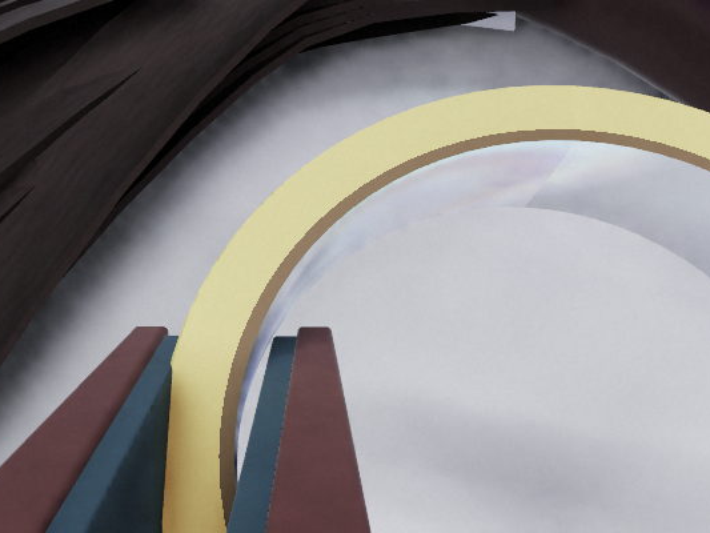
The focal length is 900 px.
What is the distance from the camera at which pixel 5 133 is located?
194 millimetres

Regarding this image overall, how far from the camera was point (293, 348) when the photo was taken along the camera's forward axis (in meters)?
0.11

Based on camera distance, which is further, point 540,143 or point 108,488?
point 540,143

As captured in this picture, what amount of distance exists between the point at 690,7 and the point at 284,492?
0.518 feet

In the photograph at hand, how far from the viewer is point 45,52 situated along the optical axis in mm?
209

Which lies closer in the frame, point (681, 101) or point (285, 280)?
point (285, 280)

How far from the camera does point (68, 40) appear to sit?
8.26 inches

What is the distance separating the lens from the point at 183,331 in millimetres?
104

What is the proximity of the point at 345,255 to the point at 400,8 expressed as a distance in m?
0.10

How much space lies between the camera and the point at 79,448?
0.08 meters

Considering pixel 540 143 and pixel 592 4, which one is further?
pixel 592 4

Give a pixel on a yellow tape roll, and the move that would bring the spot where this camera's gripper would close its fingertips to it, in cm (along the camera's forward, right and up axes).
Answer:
(458, 151), offset (-0.2, 2.9, 3.3)

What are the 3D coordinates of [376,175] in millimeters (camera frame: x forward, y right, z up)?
(111, 3, 11)

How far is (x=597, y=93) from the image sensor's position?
116mm

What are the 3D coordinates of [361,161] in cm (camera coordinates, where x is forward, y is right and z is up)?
(11.2, 0.1, 1.3)

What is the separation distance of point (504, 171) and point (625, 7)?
0.327 feet

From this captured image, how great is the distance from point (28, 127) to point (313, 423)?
0.13m

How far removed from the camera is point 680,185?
0.386 feet
